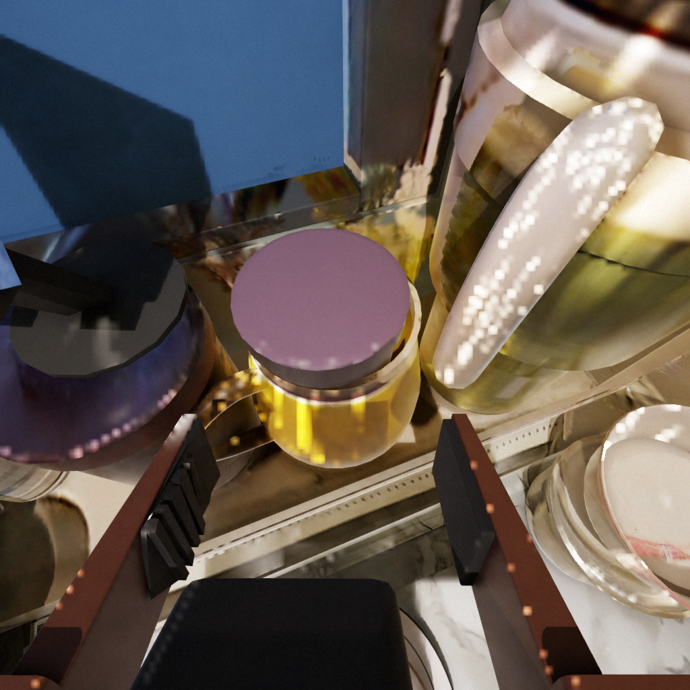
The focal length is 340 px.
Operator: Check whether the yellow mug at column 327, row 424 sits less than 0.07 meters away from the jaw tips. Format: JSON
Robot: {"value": true}
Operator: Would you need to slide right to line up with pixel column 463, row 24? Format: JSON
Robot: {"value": true}
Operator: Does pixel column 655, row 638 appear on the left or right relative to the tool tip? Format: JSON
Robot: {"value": "right"}
